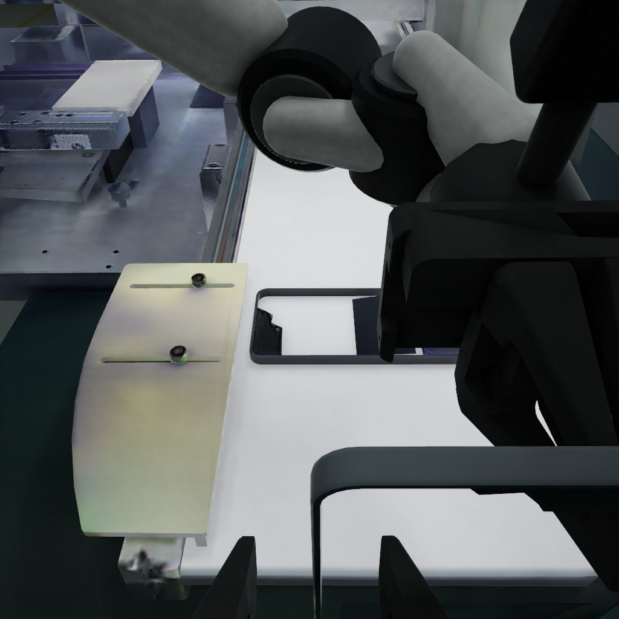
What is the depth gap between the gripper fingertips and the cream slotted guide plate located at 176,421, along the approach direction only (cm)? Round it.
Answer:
approximately 18 centimetres
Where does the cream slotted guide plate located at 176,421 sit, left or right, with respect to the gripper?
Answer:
left
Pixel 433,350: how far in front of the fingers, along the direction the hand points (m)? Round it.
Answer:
approximately 0.25 metres
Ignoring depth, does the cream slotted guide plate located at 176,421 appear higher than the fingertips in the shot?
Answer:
yes
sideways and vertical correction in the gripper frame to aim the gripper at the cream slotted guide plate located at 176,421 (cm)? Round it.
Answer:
8 centimetres to the left, then 10 centimetres down
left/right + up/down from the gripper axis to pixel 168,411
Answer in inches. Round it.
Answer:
3 inches to the left, then 4 inches down
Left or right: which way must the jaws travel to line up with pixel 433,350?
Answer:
right
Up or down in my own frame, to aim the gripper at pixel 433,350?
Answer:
down
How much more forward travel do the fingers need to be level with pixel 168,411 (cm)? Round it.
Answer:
approximately 19 centimetres
